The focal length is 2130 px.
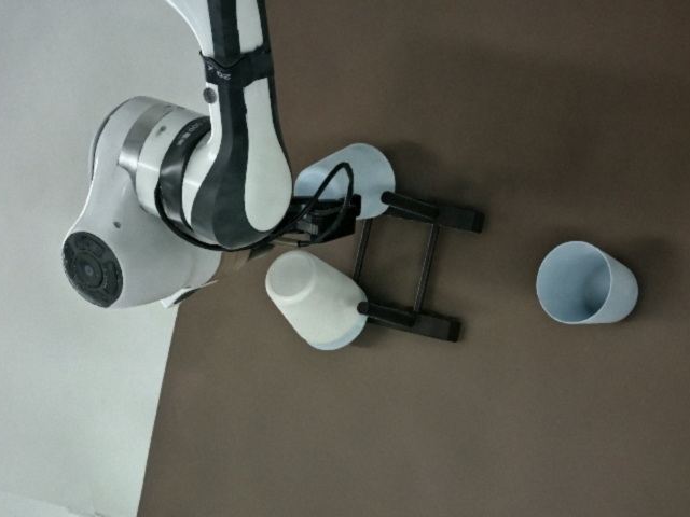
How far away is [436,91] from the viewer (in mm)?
2151

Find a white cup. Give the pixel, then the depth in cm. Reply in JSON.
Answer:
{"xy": [290, 278], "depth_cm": 205.7}

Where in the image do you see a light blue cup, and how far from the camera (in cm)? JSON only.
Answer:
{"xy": [576, 275], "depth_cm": 201.3}

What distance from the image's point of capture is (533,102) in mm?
2091

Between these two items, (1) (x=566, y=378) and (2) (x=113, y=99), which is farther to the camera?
(2) (x=113, y=99)

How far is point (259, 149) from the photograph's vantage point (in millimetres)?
1749

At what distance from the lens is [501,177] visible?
2.098 meters

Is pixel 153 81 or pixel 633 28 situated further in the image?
pixel 153 81

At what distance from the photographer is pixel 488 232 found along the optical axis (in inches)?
82.57

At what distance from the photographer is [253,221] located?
1761 millimetres

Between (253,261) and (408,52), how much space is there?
275 mm

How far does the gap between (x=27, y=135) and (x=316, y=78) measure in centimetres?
39.3

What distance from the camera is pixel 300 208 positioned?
6.550 feet

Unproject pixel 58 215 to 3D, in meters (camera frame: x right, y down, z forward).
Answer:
(-0.322, -0.048, 2.393)

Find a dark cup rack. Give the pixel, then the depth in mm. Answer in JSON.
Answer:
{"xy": [423, 323], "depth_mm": 2097}

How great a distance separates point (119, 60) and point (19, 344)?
0.338 metres

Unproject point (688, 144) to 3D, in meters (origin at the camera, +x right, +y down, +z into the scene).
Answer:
(0.321, -0.106, 1.998)

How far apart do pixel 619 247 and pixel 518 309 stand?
4.72 inches

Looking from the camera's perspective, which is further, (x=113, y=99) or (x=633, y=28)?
(x=113, y=99)

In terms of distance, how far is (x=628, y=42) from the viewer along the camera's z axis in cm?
204.5
